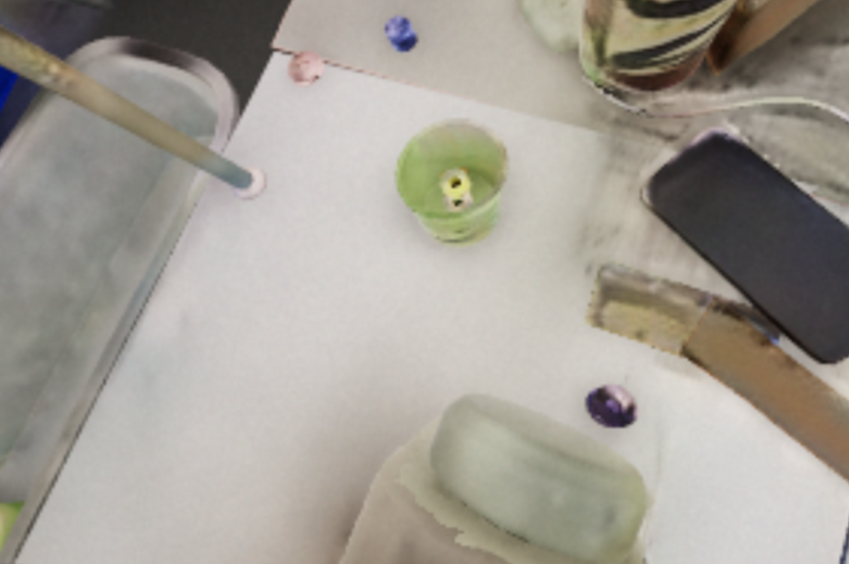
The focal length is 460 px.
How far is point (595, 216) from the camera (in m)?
0.354
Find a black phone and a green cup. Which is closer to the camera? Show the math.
Black phone: at (826, 283), depth ≈ 30.5 cm
Green cup: at (480, 162), depth ≈ 35.6 cm
Comparison: 30.5 < 35.6
Answer: black phone
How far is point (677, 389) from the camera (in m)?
0.315
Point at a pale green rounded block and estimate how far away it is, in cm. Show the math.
Pixel: (523, 459)
Opposite edges: (434, 434), (642, 524)
Span in the image = √((642 − 434)² + (524 − 434)²) = 227 px
Physical span ≈ 7.3 cm
Distance from the camera = focal length × physical span ÷ span in the image = 460 × 7.3 ÷ 227 = 14.8 cm
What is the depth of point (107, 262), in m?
0.643
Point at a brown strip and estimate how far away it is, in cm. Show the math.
Pixel: (762, 371)
Opposite edges: (783, 430), (821, 380)
Span in the image = √((821 − 783)² + (430 − 380)²) = 63 px
Physical span ≈ 4.0 cm
Distance from the camera = focal length × physical span ÷ span in the image = 460 × 4.0 ÷ 63 = 29.2 cm
